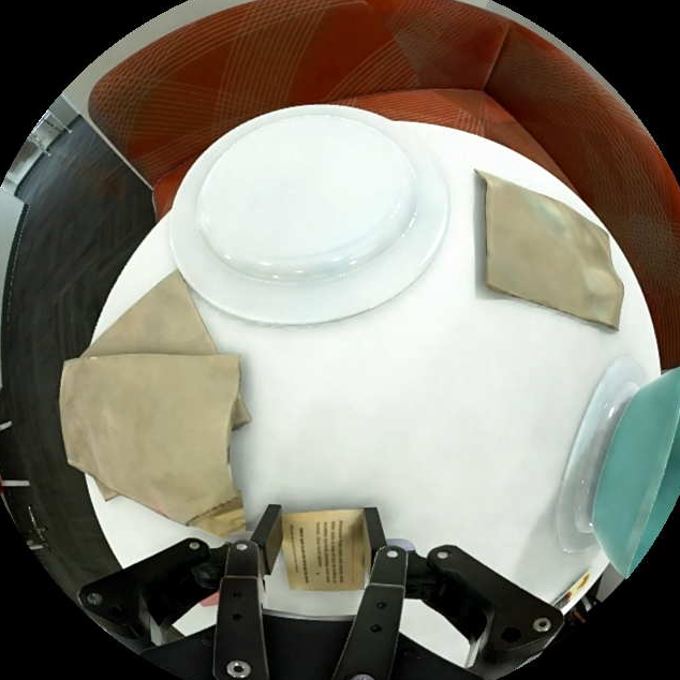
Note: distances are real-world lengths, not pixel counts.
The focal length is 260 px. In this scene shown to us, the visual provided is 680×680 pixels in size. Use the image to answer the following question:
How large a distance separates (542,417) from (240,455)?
0.183 meters

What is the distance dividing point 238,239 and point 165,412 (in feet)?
0.334

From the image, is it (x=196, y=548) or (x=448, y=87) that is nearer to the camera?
(x=196, y=548)

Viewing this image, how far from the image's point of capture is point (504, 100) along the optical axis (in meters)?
0.488

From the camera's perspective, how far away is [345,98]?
1.657 feet

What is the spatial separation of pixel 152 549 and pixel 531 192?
1.309 feet

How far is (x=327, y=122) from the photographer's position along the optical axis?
0.451 feet

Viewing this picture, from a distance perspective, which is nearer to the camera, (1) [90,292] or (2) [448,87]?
(2) [448,87]

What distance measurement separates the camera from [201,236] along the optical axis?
0.134m

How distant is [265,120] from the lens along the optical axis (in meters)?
0.147

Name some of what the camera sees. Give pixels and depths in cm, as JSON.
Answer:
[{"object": "white plate", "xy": [290, 221], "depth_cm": 12.6}, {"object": "flat tan rectangle", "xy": [528, 267], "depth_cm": 12.9}, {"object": "brown sugar packet", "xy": [314, 535], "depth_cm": 10.7}]

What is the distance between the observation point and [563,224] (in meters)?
0.132

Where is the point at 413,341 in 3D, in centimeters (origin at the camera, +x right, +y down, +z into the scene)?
(3.8, 0.1, 12.9)

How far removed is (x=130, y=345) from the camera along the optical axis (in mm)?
126

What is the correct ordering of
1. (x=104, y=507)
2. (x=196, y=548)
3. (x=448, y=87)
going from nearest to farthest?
(x=196, y=548), (x=104, y=507), (x=448, y=87)

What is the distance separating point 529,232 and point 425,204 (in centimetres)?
7.4

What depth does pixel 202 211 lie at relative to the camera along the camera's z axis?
12.9cm

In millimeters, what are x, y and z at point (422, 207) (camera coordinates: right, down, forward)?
(50, -80, 136)
